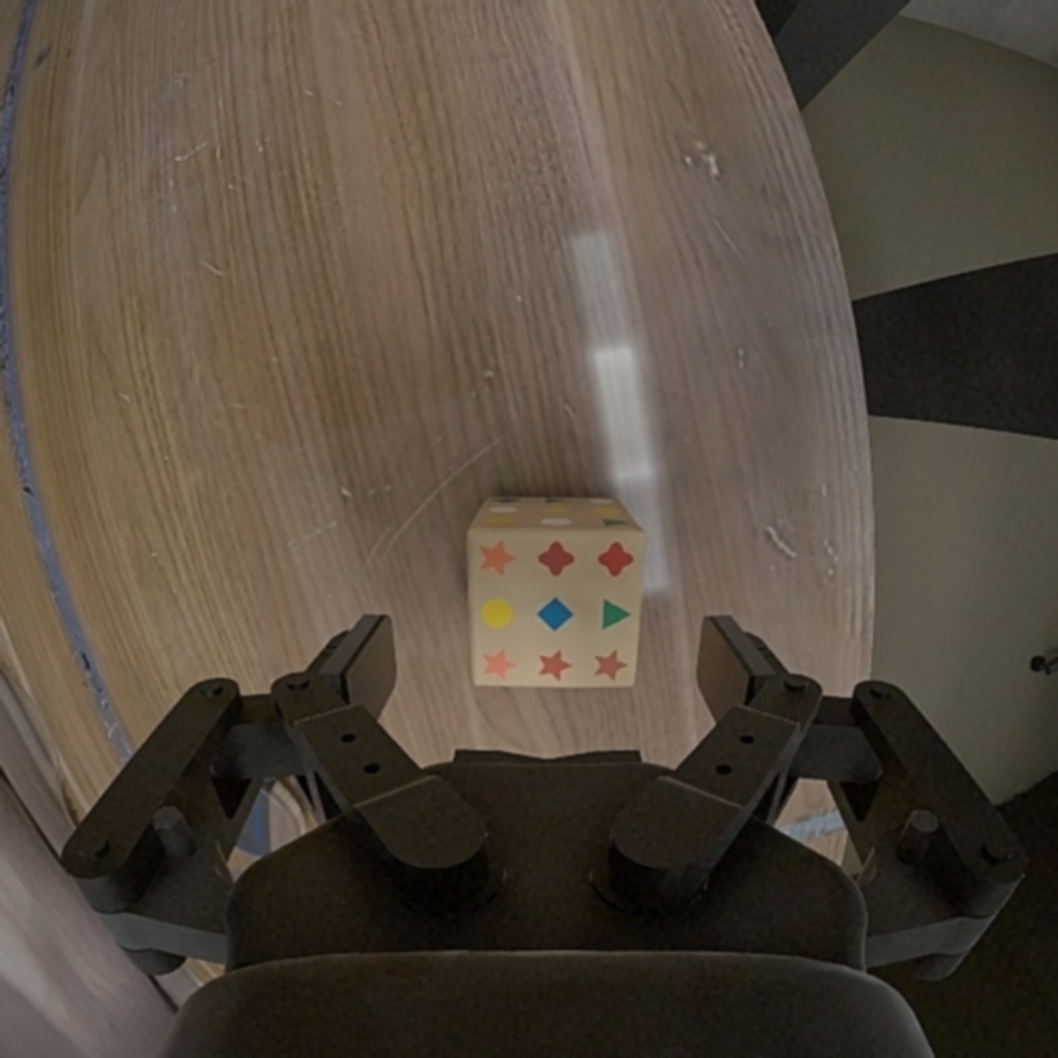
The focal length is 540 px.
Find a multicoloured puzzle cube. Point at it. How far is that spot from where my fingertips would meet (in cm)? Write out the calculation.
Where the fingertips would meet: at (546, 640), depth ≈ 15.1 cm
Multicoloured puzzle cube: at (552, 592), depth ≈ 17.5 cm
Ahead = object depth - fingertip depth = 17.5 - 15.1 = 2.4 cm
Right of the fingertips ≈ 0.3 cm
Down from the fingertips ≈ -1.1 cm
Straight-line distance = √(ahead² + right² + down²) = √(2.4² + 0.3² + (-1.1)²) = 2.7 cm
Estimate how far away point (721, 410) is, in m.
0.216
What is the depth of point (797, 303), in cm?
20.3
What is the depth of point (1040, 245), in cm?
89.1
